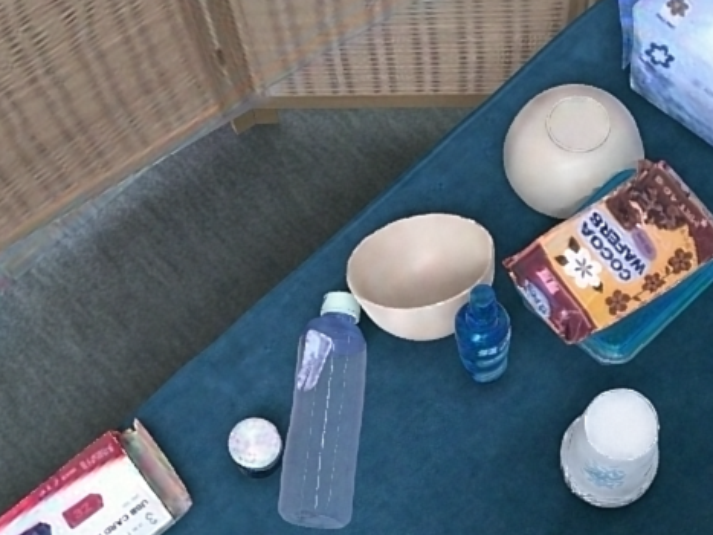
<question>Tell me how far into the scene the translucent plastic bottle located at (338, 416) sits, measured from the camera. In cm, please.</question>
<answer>Looks like 102.3 centimeters.</answer>
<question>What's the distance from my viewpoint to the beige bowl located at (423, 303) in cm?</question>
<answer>It's roughly 110.1 centimeters from the lens.</answer>
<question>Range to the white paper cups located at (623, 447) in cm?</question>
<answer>Maybe 95.4 centimeters.</answer>
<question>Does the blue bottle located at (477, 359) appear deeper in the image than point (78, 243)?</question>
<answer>no</answer>
